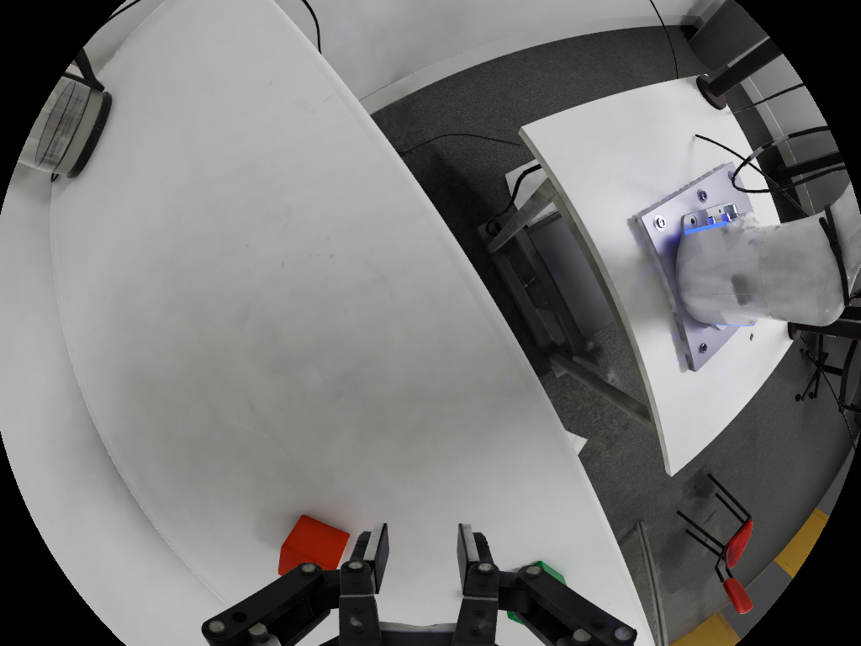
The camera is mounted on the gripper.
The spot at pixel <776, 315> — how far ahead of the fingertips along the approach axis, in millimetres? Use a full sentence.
Along where the gripper points, the separation between its tips and the spot at pixel <776, 315> is 25 mm.
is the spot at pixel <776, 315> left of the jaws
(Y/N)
N
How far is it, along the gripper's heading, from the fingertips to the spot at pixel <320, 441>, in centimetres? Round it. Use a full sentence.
Along where the gripper points, the separation between its tips and the spot at pixel <320, 441> is 8 cm.
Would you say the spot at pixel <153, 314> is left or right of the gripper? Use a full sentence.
Relative to my fingers, the spot at pixel <153, 314> is on my left.
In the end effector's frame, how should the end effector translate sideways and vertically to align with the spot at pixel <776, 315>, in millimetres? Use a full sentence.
The sideways and vertical offset from the gripper's axis to the spot at pixel <776, 315> is 376 mm to the right and 127 mm up.
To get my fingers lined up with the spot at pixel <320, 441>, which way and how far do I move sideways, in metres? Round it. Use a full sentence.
The horizontal offset in the image from the tool tip to the spot at pixel <320, 441> is 0.08 m to the left.
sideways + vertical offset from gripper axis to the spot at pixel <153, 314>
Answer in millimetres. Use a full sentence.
In gripper coordinates, pointing the fingers straight at the spot at pixel <153, 314> calls for a shift of 279 mm to the left and 132 mm up.
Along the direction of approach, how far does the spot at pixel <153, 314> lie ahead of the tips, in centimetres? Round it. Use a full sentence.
Along the gripper's pointing direction, the spot at pixel <153, 314> lies ahead of the fingertips by 7 cm.
